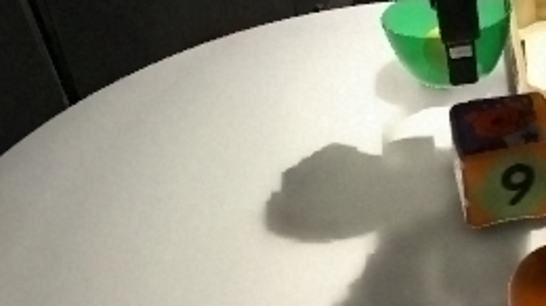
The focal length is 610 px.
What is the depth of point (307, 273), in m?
0.475
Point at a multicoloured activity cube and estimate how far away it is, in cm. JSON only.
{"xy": [490, 141], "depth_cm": 44.0}
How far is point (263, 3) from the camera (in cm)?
223.4
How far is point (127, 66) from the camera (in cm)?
131.4
